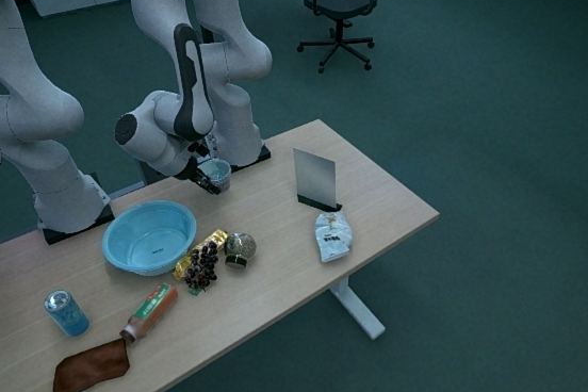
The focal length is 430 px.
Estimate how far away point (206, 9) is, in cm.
107.6
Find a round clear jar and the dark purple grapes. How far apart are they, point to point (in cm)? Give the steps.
Round clear jar: at (243, 245), depth ~ 109.5 cm
Dark purple grapes: at (210, 262), depth ~ 108.7 cm
Offset across the image ~ 9.2 cm
Depth offset = 109.5 - 108.7 = 0.8 cm
Distance = sqrt(offset across the image**2 + depth offset**2) = sqrt(9.2**2 + 0.8**2) = 9.2 cm
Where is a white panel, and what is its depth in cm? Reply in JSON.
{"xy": [313, 175], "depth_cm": 123.5}
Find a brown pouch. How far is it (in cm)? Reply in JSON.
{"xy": [110, 362], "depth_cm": 93.4}
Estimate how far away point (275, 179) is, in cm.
138.1
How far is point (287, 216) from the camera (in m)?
1.271
